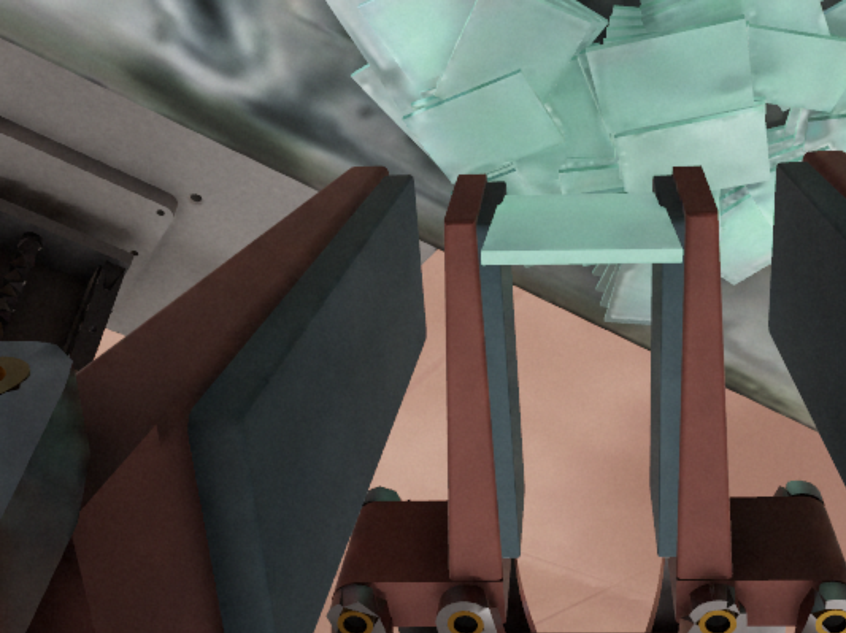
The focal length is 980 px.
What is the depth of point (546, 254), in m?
0.12
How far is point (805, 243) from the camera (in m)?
0.09
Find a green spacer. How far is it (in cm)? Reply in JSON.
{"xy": [611, 221], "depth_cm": 13.0}
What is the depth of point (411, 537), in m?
0.17
